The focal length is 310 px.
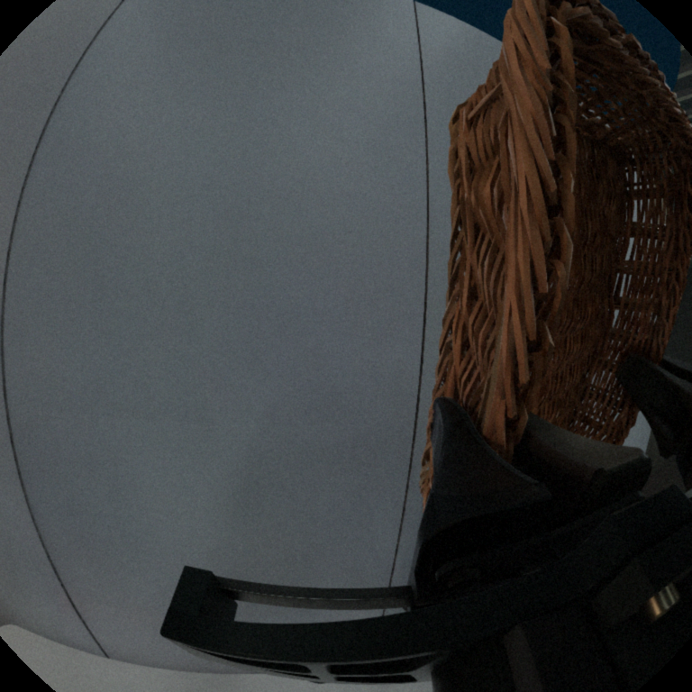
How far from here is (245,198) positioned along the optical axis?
22.4 centimetres

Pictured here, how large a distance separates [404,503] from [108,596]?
36.1 cm

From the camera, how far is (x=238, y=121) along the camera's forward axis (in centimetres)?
21.4

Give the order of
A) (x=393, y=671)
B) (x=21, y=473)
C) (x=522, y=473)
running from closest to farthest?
(x=393, y=671)
(x=522, y=473)
(x=21, y=473)

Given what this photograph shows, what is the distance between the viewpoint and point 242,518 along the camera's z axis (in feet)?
0.786

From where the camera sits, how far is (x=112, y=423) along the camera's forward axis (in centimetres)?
20.0

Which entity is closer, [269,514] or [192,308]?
[192,308]

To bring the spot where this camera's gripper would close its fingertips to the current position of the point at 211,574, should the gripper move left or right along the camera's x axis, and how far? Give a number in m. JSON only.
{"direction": "left", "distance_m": 0.078}

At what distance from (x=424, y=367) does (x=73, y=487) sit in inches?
14.06

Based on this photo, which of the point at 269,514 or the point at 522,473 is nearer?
the point at 522,473

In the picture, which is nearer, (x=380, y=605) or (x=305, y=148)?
(x=380, y=605)

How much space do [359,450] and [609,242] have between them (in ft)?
0.836

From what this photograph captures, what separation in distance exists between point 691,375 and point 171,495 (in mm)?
417

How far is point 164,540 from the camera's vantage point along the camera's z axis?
216 millimetres

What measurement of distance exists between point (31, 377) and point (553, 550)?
0.339 meters

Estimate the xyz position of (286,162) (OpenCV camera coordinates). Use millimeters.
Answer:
(-51, -157, 232)

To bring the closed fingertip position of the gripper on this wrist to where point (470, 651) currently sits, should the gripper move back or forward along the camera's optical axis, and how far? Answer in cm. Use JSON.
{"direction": "back", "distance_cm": 9.2}

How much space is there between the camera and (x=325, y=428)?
25.9 cm

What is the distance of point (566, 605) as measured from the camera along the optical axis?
24mm

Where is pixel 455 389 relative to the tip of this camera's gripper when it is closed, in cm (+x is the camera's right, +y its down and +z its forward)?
(0.4, -0.7, 2.4)

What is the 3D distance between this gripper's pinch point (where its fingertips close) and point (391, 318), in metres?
0.163

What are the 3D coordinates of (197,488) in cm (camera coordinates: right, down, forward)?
(-12.7, 12.2, 22.6)

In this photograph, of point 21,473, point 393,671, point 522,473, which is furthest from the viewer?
point 21,473

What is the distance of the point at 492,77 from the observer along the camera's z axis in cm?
6.0

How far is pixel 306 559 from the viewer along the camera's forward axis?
0.261 meters

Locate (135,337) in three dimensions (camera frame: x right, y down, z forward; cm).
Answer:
(-16.4, -0.7, 20.4)

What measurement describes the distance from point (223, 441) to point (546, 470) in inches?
9.04
